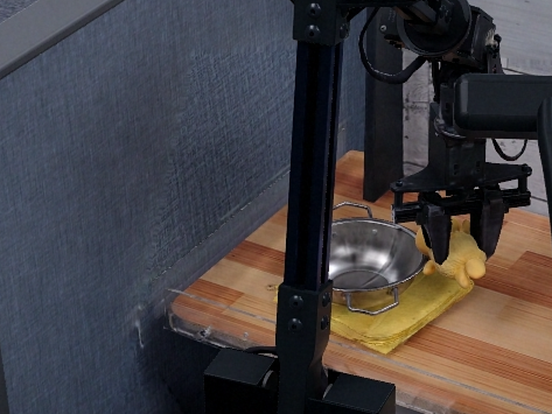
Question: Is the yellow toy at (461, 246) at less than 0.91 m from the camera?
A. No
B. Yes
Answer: A

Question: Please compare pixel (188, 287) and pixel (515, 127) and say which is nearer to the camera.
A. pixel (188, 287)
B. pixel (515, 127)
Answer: B

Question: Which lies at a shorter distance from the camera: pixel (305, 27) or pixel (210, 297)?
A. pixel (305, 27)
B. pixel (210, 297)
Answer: A

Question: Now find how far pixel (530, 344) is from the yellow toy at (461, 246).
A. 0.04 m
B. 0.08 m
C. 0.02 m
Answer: B

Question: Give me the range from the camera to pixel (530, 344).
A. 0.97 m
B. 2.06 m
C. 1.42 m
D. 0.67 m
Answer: C

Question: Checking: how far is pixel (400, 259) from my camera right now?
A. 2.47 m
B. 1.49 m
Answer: B

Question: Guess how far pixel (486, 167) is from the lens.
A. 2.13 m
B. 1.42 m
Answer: B

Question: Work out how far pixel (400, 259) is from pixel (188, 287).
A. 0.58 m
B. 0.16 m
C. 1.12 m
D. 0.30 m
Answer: B

